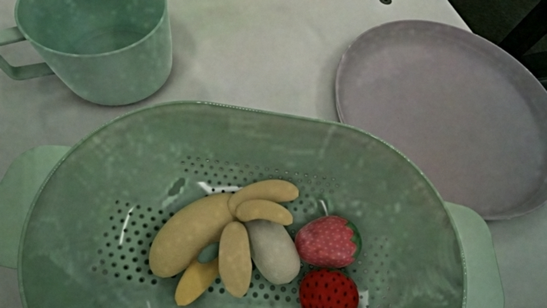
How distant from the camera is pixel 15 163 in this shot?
198mm

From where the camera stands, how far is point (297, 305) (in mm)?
265

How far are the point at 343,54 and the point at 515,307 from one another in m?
0.30

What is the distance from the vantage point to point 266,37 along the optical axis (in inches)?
16.06

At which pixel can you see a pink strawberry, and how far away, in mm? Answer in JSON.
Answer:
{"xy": [319, 238], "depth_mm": 253}

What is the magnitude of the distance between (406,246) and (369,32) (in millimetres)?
271

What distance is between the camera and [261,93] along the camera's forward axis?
367 mm

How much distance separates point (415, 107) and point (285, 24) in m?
0.20

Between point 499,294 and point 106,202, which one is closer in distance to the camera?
point 499,294

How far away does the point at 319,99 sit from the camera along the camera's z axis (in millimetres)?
373

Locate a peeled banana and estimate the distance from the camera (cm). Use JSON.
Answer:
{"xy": [223, 220], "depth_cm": 25.3}

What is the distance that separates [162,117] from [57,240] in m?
0.10

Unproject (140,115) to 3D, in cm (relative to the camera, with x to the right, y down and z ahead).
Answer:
(-9.4, -2.7, 22.9)

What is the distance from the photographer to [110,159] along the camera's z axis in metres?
0.24

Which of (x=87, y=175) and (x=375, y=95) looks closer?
(x=87, y=175)

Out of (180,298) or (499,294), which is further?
(180,298)

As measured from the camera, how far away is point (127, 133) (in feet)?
0.77

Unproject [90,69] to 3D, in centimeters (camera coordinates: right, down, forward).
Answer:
(-15.5, -7.1, 27.4)

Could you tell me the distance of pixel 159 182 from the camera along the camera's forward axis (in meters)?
0.28
